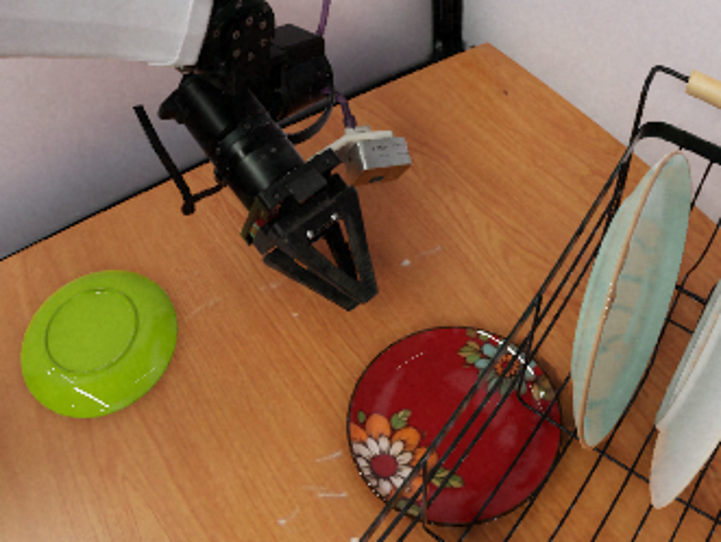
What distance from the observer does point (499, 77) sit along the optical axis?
709 millimetres

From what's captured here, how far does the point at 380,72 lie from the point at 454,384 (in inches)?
18.64

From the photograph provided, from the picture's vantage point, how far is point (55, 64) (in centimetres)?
54.7

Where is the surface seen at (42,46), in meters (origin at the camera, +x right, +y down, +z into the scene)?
(-0.168, -0.119, 0.293)

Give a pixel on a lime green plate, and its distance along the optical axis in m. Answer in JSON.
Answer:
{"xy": [94, 373], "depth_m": 0.482}

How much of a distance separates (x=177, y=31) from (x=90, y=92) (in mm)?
295

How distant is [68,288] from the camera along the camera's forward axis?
53.9cm

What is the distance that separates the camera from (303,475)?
1.479 feet

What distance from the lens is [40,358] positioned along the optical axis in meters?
0.49

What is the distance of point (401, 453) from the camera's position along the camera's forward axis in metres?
0.45

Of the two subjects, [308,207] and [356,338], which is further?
[356,338]

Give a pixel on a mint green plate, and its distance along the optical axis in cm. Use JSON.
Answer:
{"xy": [648, 277], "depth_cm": 43.6}

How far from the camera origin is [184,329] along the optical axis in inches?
20.75

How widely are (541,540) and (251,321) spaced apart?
0.29 m

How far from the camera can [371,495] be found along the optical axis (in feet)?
1.45

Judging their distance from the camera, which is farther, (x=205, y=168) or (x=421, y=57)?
(x=421, y=57)

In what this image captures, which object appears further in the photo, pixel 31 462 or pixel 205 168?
pixel 205 168

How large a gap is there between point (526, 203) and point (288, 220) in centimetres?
27.4

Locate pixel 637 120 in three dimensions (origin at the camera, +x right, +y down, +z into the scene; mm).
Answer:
(200, -103, 417)
